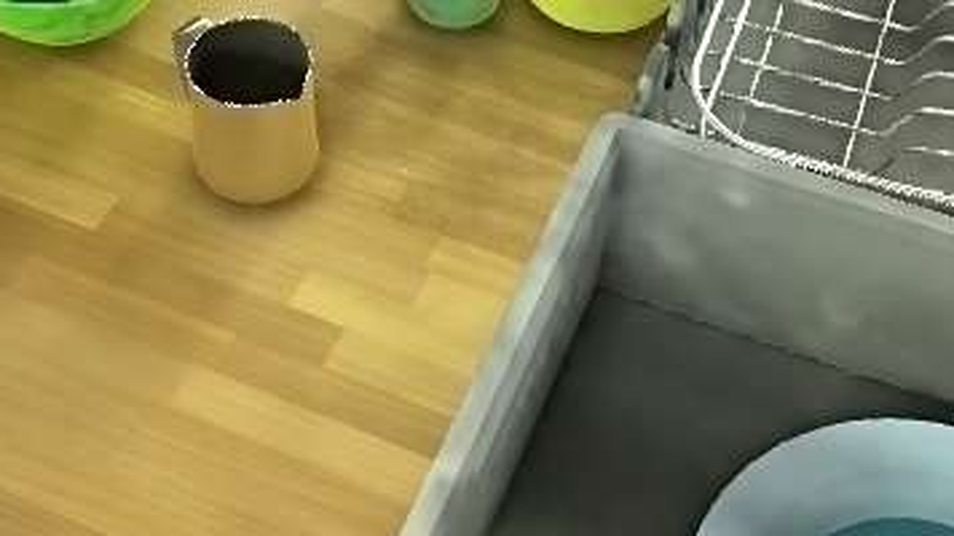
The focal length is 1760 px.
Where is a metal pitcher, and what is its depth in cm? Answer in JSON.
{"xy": [274, 95], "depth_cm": 101.0}
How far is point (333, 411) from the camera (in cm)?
89.9
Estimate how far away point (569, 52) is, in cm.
107.7
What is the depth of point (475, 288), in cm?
95.5
